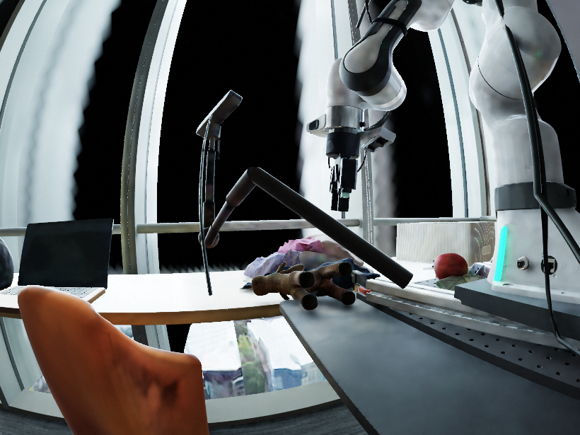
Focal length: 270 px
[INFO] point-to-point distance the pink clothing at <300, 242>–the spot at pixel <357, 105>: 41 cm
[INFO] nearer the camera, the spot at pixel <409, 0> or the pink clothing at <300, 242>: the spot at pixel <409, 0>
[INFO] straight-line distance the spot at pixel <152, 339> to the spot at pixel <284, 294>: 78 cm
